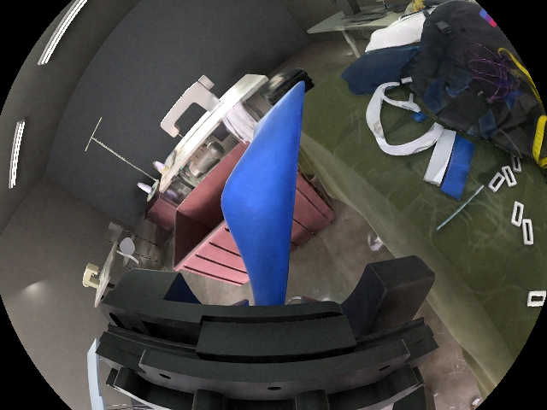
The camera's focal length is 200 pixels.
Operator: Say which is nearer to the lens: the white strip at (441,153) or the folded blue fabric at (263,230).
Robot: the folded blue fabric
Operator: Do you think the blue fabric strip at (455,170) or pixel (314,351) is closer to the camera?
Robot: pixel (314,351)
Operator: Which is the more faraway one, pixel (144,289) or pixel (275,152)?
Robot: pixel (275,152)
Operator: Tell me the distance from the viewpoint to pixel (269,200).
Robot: roughly 10.4 cm
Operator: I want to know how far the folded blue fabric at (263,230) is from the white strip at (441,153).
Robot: roughly 32.1 cm
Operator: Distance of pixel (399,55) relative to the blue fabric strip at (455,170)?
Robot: roughly 39.3 cm
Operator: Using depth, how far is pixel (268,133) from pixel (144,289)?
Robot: roughly 10.7 cm
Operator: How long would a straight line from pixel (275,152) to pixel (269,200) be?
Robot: roughly 2.7 cm
